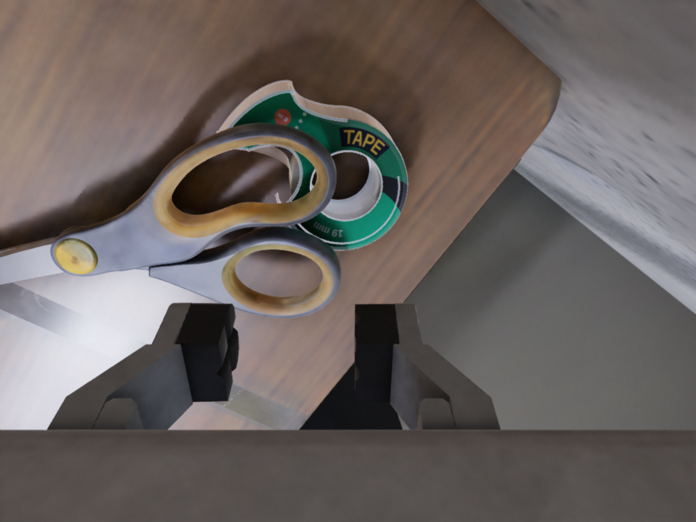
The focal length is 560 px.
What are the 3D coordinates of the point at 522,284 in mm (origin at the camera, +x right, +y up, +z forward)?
(417, -56, 1330)

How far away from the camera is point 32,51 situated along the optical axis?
209 millimetres

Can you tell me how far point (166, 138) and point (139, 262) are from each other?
52mm

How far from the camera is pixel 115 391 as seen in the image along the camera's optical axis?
0.350 ft

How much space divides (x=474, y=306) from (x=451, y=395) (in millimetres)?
1267

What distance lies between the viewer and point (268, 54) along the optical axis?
22.1 cm

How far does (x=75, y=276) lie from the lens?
249mm

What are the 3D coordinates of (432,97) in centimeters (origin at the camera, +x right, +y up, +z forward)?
(3.6, 7.0, 23.8)

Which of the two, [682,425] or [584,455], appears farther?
[682,425]

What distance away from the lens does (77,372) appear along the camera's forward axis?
0.887ft

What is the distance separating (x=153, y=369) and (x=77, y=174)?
149 millimetres

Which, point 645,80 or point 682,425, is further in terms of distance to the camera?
point 682,425

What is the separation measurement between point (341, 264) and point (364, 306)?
0.135m

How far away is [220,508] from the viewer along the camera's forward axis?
0.252 feet

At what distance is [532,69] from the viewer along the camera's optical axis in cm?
23.9

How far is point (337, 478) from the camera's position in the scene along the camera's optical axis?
8.1cm

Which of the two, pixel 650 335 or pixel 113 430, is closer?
pixel 113 430
